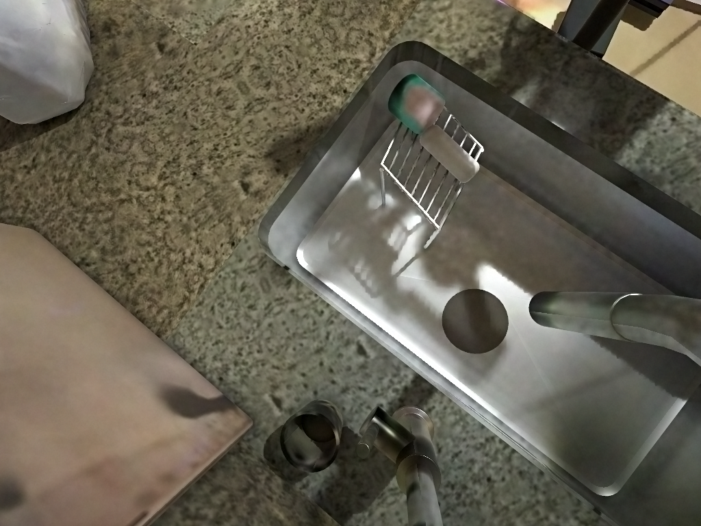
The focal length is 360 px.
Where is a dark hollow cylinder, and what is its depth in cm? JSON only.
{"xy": [323, 429], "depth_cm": 41.0}
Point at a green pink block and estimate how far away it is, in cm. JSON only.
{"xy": [424, 105], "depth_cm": 41.6}
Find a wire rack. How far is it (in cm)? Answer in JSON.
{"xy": [408, 194], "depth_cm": 46.1}
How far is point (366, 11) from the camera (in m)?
0.453
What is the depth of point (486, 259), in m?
0.620
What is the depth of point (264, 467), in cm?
40.5
